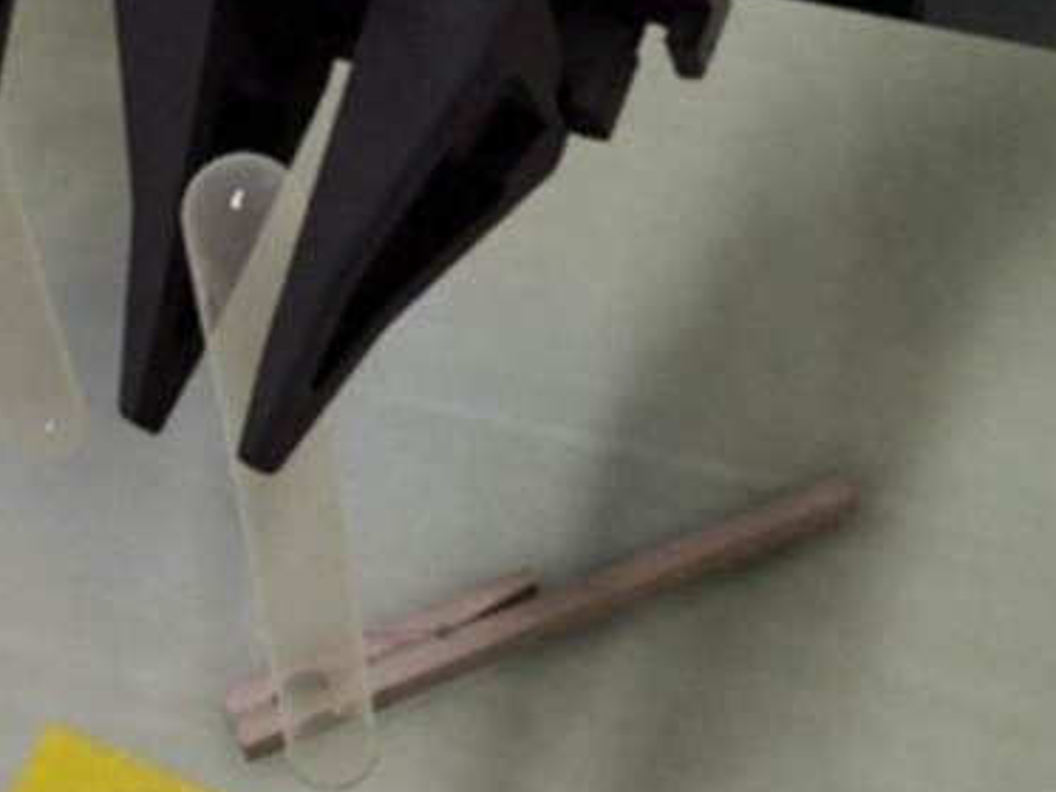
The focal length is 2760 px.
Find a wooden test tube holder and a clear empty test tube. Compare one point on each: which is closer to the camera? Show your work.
Wooden test tube holder: pixel (482, 637), depth: about 73.8 cm
Clear empty test tube: pixel (321, 719), depth: about 56.4 cm
Depths: 56.4 < 73.8
Closer to the camera: clear empty test tube
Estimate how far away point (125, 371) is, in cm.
43.7
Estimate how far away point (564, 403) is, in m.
0.778
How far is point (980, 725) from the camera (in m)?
0.729
